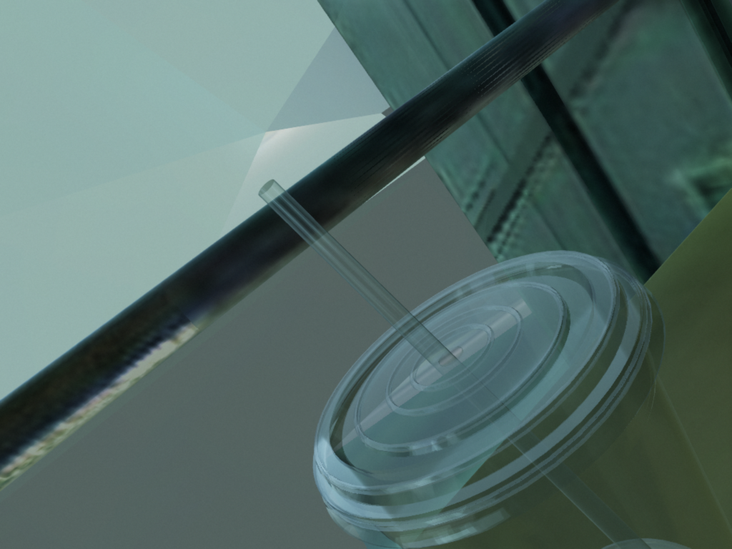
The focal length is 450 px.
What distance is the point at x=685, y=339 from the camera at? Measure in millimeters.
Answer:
234 millimeters.
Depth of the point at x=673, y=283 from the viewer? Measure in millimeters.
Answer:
278 millimeters.
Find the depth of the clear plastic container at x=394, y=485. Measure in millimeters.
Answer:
83 millimeters.
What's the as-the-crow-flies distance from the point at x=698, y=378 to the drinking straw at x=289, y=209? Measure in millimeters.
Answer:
209 millimeters.
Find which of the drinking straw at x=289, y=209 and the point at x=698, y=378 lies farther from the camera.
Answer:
The point at x=698, y=378.
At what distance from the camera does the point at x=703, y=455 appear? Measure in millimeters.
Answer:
178 millimeters.
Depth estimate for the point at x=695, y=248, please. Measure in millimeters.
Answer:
294 millimeters.
